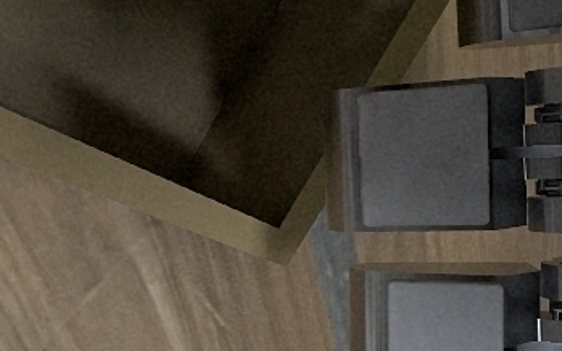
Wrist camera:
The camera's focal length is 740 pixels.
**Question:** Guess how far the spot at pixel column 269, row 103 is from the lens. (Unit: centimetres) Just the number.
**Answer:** 25.1

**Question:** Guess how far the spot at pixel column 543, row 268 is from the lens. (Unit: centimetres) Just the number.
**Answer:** 15.1

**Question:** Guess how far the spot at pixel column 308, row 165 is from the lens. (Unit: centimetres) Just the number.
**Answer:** 23.2

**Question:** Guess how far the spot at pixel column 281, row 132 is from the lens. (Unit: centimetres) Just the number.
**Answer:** 24.3

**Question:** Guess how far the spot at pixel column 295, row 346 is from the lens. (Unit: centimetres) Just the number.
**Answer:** 35.6

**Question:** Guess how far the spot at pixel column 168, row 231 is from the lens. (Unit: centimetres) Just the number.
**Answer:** 27.7

